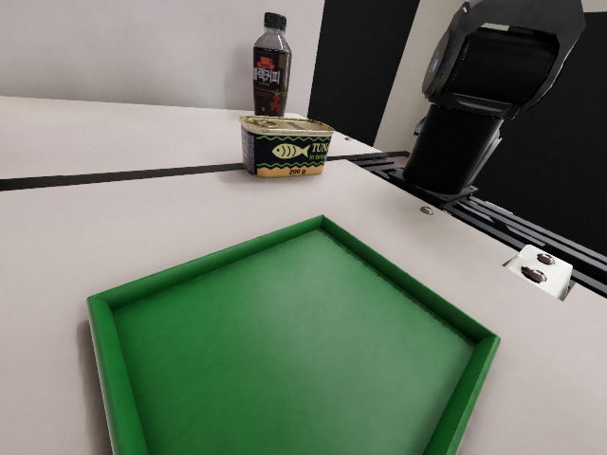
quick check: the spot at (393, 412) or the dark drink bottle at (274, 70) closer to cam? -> The spot at (393, 412).
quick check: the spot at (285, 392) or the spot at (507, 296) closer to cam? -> The spot at (285, 392).
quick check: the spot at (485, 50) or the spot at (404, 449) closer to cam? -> The spot at (404, 449).
